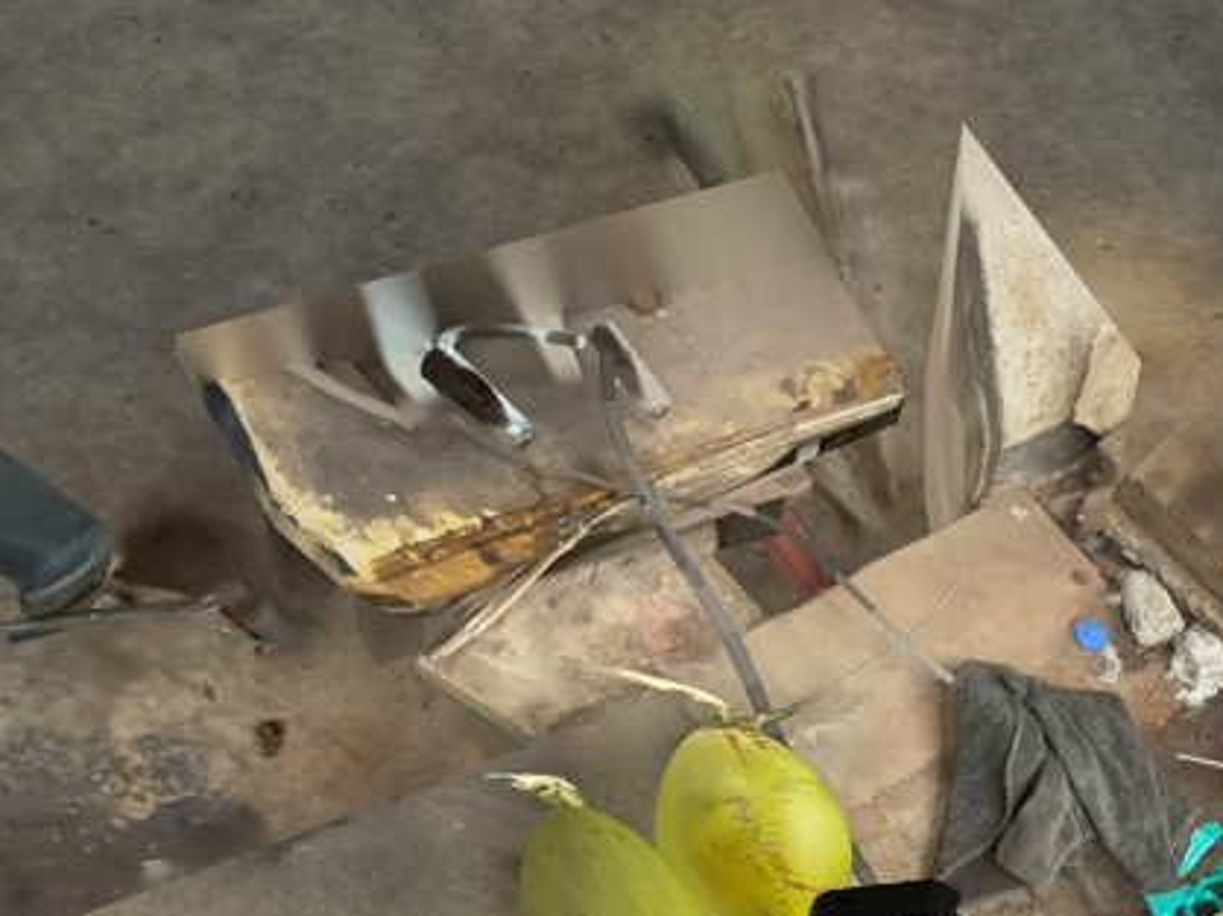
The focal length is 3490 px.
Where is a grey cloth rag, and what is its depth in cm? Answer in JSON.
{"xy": [1013, 797], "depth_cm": 301.2}
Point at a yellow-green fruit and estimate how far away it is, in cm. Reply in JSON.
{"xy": [735, 800], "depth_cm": 288.1}
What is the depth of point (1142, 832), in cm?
300.6
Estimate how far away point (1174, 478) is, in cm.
322.9
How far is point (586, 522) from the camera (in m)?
3.074
